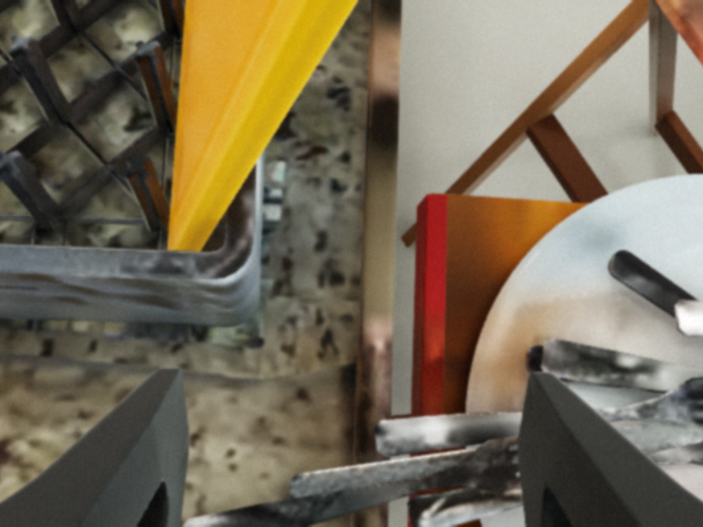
<question>Work out how far the surface at <563, 430> is from the camera's viewpoint. Use centimetres. Digits only.</question>
<answer>9.6</answer>
<question>Depth reading at the table knife near <619, 265>? Use centimetres. Digits only.</question>
<answer>43.0</answer>
<question>is the metal utensil near <497, 456> nearer to camera compared to the grey dish rack near <147, 272>
(Y/N)</question>
<answer>N</answer>
<question>How far back from the lens is the surface at <664, 243>? Use centimetres. Digits only.</question>
<answer>44.1</answer>
<question>Camera-to-surface at <648, 430> range? Use centimetres. Digits only.</question>
<answer>40.9</answer>
